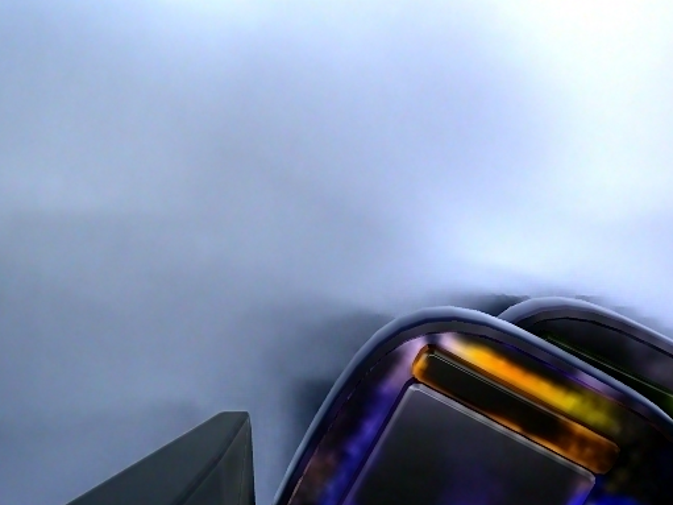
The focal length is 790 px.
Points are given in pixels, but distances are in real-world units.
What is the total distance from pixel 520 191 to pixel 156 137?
38mm

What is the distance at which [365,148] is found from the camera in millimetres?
83

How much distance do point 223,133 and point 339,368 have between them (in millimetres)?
28

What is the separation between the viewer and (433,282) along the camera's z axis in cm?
8.4

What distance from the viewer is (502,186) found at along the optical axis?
0.08 m

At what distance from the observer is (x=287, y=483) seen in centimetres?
6.9

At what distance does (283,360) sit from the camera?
86mm

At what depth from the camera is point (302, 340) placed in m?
0.09

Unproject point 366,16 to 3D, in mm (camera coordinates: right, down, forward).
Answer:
(3, -24, 81)

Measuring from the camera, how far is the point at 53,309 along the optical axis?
0.09 m

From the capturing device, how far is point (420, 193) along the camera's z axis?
0.08 m

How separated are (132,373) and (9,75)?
3.4cm

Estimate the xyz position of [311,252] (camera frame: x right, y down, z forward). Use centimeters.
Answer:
(-0.3, 0.0, 8.4)

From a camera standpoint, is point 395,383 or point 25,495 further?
point 25,495

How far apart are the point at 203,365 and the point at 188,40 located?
34 millimetres

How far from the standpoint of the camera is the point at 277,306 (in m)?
0.09

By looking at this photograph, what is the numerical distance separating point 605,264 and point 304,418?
3.6 centimetres

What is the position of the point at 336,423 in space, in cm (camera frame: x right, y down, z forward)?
(0.0, 1.5, 6.9)
